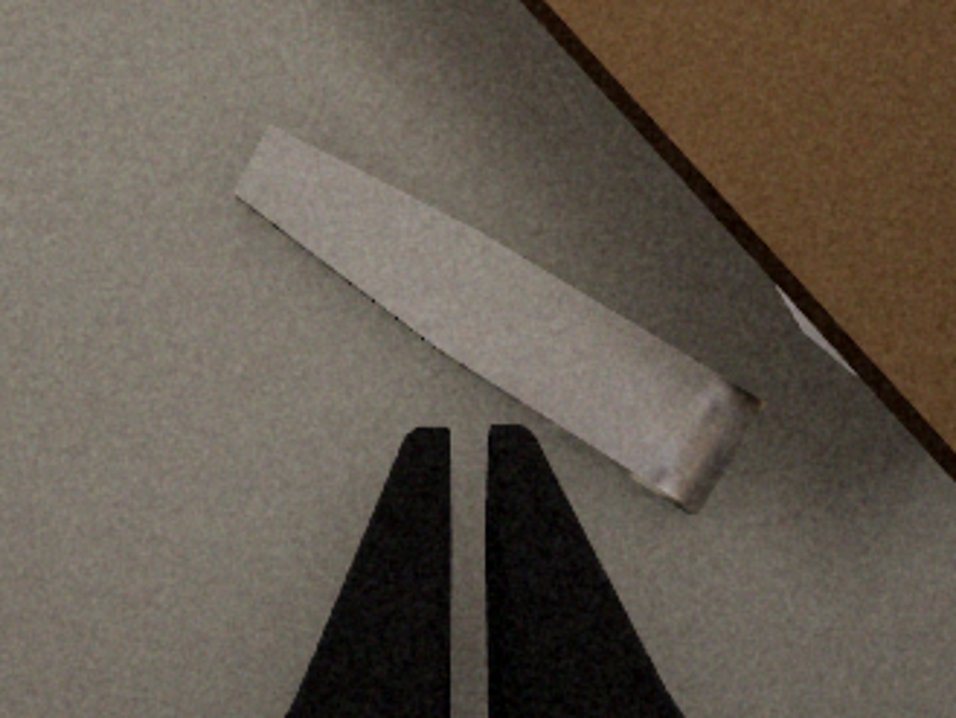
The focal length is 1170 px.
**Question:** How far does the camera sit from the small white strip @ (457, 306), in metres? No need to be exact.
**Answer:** The small white strip @ (457, 306) is at a depth of 0.14 m.

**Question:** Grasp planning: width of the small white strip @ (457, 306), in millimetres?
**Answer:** From the image, the width of the small white strip @ (457, 306) is estimated at 15 mm.

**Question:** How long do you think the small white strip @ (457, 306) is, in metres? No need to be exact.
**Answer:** Based on the photo, the length of the small white strip @ (457, 306) is estimated at 0.07 m.

